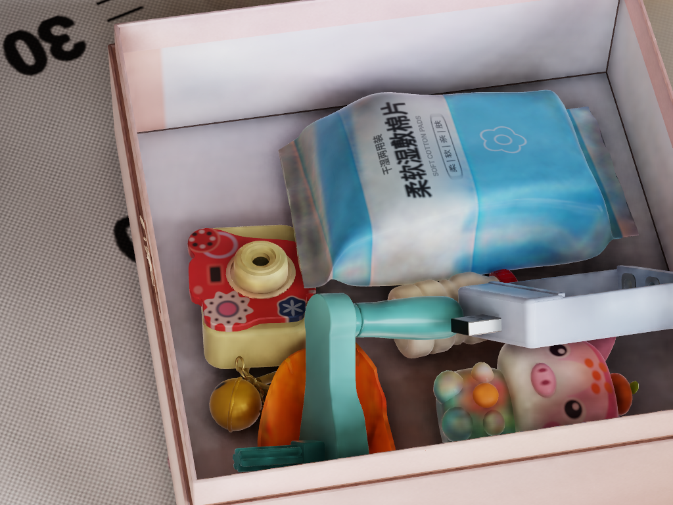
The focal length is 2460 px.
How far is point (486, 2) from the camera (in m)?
0.93
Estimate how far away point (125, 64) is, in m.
0.92
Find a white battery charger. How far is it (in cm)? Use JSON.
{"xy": [601, 292], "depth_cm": 84.6}
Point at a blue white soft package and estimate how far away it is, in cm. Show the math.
Position in the image: (347, 194)
Edge pixels: (289, 203), (611, 159)
Apparent size = √((611 - 289)² + (203 - 159)²) = 325 px
Real size ≈ 12.3 cm
Distance from the camera = focal length · real size / apparent size = 2460 · 12.3 / 325 = 93.1 cm
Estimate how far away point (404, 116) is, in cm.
90.4
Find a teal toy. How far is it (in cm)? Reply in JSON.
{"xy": [334, 363], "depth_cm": 83.8}
